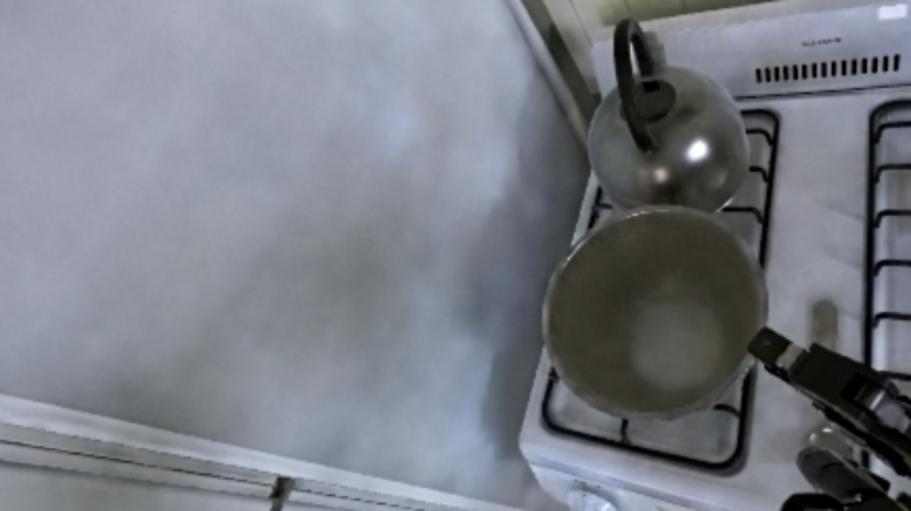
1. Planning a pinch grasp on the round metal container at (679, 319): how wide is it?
~21.3 cm
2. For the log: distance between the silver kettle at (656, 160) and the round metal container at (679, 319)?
~17.8 cm
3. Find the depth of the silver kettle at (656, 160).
~60.7 cm
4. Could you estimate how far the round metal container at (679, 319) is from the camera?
~62.3 cm
